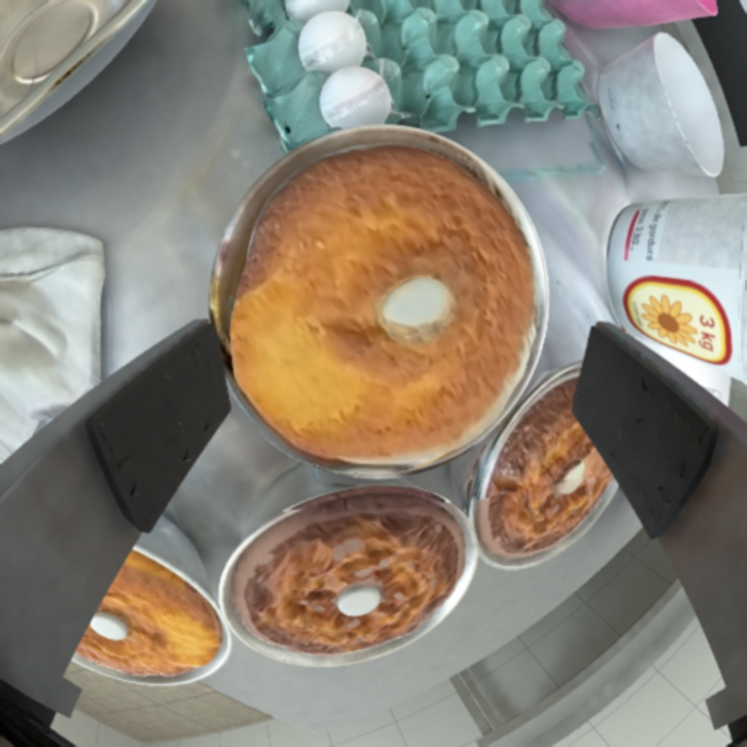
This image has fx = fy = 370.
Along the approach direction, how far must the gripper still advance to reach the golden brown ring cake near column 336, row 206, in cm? About 10.3cm, forward only.
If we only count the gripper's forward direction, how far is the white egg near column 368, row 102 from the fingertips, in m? Approximately 0.140m.
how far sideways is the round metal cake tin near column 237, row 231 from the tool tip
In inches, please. From here, 3.0in to the left.
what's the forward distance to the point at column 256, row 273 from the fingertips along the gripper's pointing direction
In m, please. It's 0.085m.
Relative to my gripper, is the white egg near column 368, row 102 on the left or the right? Left, as far as I can tell.
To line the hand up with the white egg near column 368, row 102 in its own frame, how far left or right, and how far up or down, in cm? Go 1.8cm to the left and 9.7cm up.
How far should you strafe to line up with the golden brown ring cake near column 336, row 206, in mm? 31mm to the left or so.
